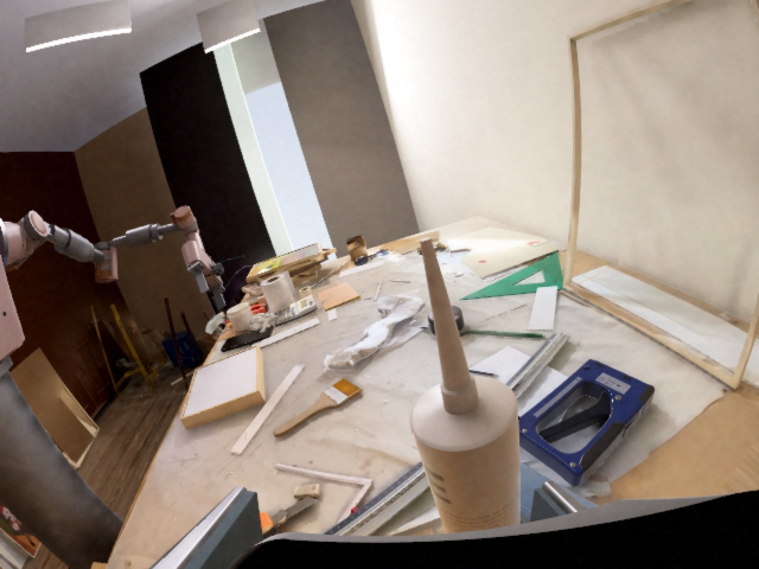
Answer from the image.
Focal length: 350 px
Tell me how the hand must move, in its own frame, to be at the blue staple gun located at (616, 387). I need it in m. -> right: 0.286 metres / down: 0.033 metres / forward: 0.274 metres
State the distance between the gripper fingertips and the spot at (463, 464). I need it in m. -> approx. 0.077 metres
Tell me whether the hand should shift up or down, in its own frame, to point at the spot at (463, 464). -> down
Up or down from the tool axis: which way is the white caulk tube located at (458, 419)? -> up
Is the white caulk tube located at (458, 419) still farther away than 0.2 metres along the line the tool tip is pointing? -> no
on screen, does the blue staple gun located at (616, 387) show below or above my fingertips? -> above
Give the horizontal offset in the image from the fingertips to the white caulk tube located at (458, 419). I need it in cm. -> right: 3.3 centimetres
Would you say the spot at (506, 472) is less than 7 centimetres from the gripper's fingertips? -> no
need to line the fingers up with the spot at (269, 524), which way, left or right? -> left
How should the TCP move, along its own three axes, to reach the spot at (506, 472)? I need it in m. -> right: 0.062 metres / down: 0.023 metres / forward: 0.078 metres
